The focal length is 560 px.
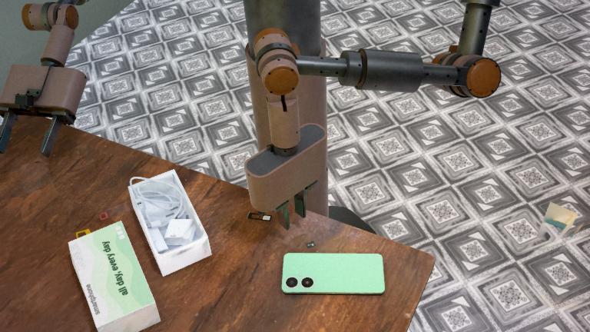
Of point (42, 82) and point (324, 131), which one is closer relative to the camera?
point (324, 131)

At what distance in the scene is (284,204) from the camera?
0.892 metres

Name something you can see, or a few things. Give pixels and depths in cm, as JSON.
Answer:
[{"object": "mint green smartphone", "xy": [311, 282], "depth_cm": 91.3}, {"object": "white charger plug", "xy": [185, 230], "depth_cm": 97.3}, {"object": "white charging cable", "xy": [139, 194], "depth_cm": 102.6}]

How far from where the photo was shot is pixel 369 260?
3.085 feet

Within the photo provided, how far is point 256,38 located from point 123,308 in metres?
0.451

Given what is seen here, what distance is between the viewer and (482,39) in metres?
0.880

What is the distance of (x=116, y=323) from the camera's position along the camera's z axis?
840mm

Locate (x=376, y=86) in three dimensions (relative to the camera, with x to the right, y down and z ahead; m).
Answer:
(0.117, -0.115, 0.806)

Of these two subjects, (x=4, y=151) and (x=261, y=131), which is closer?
(x=4, y=151)

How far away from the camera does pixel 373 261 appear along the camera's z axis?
93.8cm

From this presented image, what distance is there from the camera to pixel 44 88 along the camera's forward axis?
1029 millimetres

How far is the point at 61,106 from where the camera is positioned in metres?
1.013

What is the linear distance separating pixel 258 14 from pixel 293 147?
37.8cm

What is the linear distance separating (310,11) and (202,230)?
0.477 m

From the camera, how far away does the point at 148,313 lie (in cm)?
86.2

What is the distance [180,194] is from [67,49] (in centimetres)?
37.0

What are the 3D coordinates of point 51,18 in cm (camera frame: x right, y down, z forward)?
(-48.1, -29.0, 110.2)

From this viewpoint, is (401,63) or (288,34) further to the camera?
(288,34)
